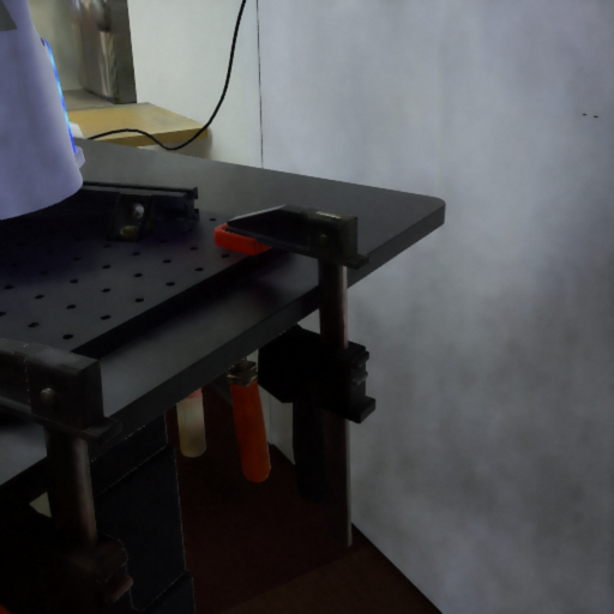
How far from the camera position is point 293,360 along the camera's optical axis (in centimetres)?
50.9

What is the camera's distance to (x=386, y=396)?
1238 millimetres

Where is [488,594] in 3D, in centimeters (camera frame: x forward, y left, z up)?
(112.5, -26.0, -41.1)

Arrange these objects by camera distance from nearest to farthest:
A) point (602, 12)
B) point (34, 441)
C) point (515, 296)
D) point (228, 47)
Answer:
point (34, 441)
point (602, 12)
point (515, 296)
point (228, 47)

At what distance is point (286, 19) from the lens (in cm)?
123.9

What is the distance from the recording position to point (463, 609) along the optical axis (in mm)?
1189

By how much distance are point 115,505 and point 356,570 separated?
37.03 inches

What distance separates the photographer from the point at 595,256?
2.705ft

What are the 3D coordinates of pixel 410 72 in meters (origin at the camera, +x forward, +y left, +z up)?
(1.011, -0.133, 0.302)

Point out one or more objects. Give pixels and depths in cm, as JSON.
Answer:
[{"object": "clamp", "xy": [324, 452], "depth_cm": 53.7}]

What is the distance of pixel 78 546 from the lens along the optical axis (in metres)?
0.33

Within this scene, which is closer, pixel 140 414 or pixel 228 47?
pixel 140 414

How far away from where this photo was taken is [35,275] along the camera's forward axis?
46.2 centimetres

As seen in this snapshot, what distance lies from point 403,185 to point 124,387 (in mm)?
769

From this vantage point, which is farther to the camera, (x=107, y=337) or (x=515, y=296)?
(x=515, y=296)

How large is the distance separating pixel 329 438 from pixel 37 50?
0.982 feet

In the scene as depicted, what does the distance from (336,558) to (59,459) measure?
112.9 centimetres

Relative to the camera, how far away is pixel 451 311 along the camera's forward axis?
3.447 ft
